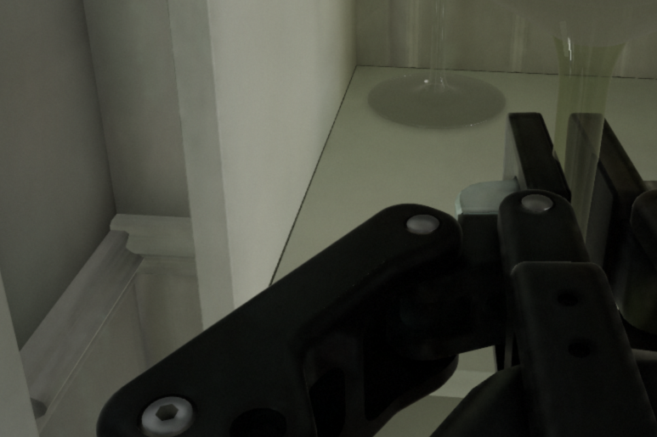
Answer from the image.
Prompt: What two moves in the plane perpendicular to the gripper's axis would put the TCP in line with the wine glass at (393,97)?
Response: left: 3.6 centimetres and down: 10.2 centimetres

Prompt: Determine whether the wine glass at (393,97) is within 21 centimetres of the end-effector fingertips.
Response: no

